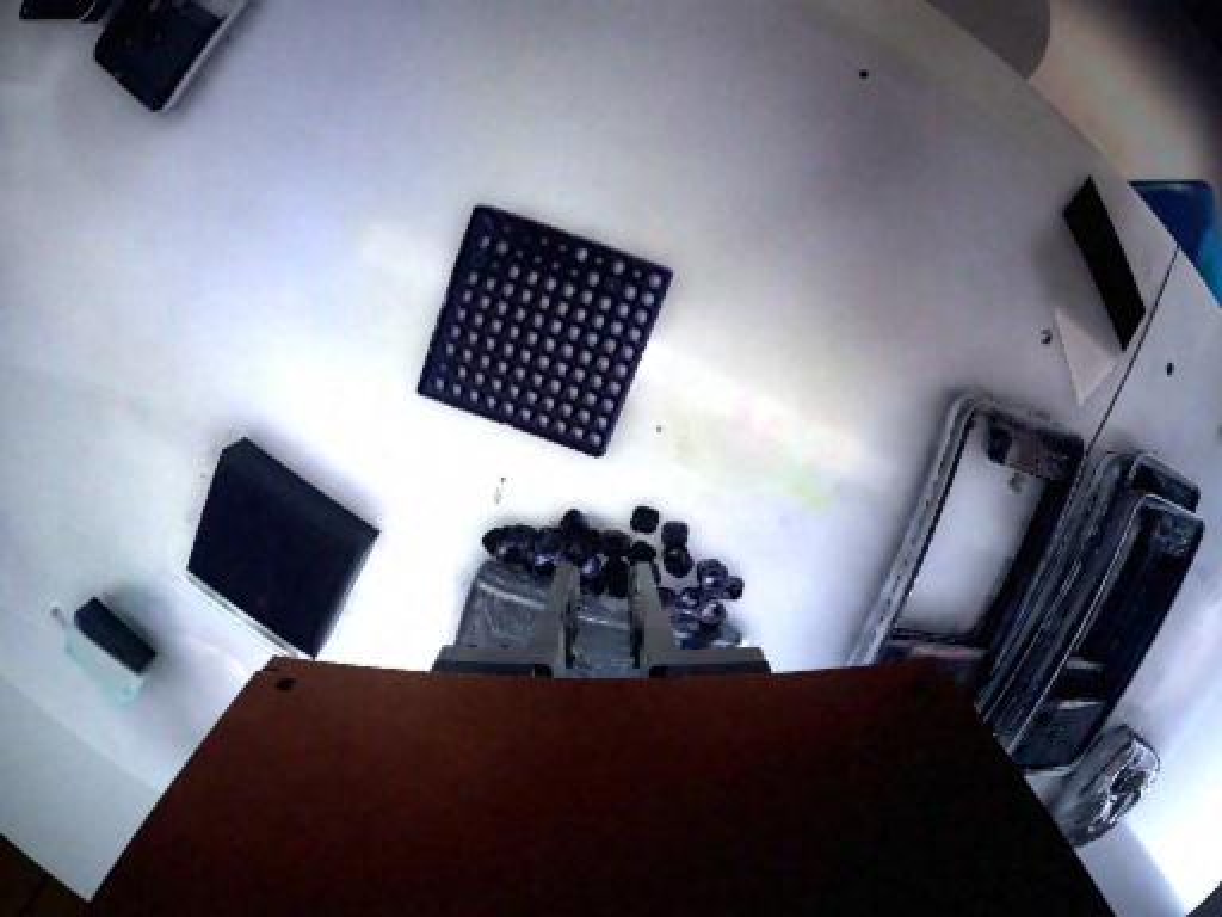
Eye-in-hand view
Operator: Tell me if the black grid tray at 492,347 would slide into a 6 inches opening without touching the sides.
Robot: Yes
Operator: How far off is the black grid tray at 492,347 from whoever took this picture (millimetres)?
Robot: 225 millimetres
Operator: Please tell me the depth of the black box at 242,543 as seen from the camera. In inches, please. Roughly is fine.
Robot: 9 inches
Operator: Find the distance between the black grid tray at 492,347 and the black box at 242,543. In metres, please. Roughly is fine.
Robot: 0.15 metres
